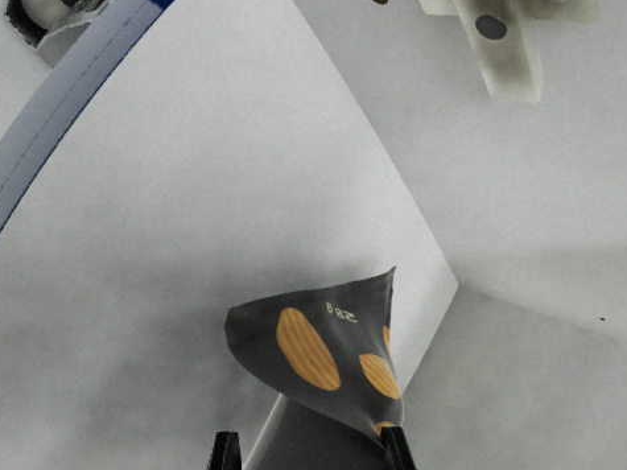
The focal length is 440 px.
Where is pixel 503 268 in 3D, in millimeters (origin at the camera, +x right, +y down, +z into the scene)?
(128, 25, 280)

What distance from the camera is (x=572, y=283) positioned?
9.43 inches

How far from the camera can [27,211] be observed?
101mm

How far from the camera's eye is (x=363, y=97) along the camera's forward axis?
0.607ft

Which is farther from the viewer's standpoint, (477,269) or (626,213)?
(477,269)

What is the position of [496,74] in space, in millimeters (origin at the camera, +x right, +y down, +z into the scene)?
(52, -44, 111)

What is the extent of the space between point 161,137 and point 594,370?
1.090ft

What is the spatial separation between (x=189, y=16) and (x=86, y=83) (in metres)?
0.038

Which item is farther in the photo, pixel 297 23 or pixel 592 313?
pixel 592 313

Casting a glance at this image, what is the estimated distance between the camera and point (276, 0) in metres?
0.141

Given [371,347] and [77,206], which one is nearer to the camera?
[77,206]

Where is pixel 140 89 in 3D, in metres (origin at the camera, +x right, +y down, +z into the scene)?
(-0.050, -0.041, 0.115)

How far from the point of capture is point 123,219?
0.124 m

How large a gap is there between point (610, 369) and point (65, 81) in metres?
0.379

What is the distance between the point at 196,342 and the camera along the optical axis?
0.162m

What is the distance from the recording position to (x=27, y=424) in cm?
11.5

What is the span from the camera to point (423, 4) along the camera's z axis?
0.372 feet

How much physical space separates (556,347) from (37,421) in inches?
13.27

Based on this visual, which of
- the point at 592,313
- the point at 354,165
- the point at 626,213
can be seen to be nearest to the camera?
the point at 626,213

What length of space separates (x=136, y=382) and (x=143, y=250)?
0.168 ft

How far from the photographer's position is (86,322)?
124 mm

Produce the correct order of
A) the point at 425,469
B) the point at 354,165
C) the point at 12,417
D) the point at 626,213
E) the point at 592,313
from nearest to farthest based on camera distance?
the point at 12,417
the point at 626,213
the point at 354,165
the point at 592,313
the point at 425,469
